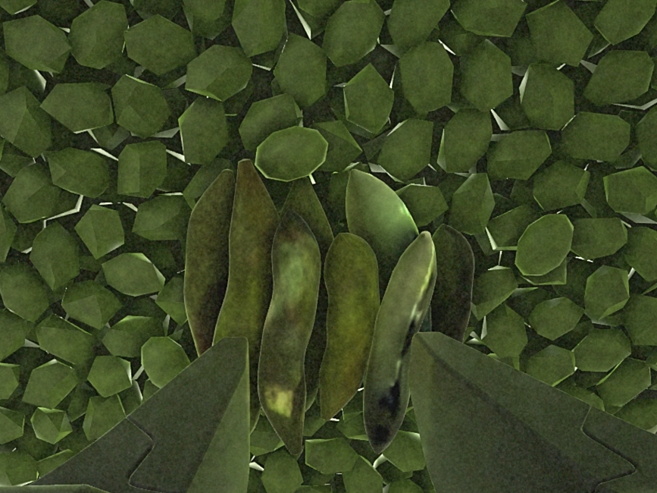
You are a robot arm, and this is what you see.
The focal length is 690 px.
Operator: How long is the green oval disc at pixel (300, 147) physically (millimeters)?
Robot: 14
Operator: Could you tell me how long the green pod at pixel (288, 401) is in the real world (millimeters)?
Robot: 40
